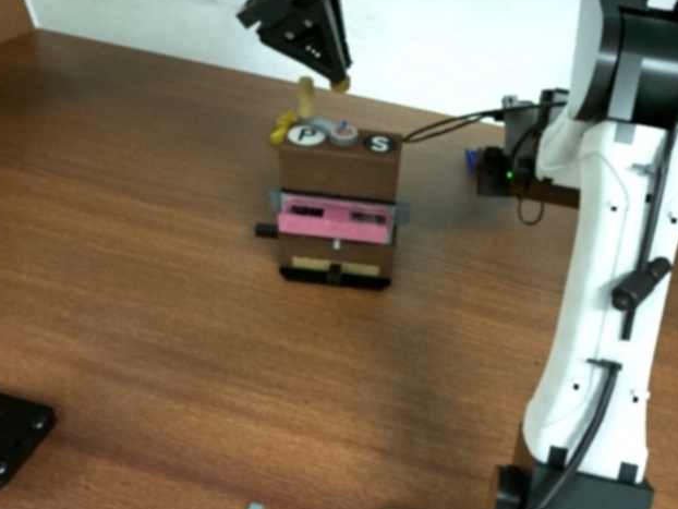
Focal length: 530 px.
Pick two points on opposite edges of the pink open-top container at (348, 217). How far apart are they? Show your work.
Physical size: about 15.9 cm
Opposite edges: (270, 208), (407, 224)
Size in pixels = sqrt((407 - 270)^2 + (224 - 208)^2) = 138 px
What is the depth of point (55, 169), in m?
0.742
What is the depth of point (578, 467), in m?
0.282
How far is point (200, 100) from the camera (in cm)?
93.5
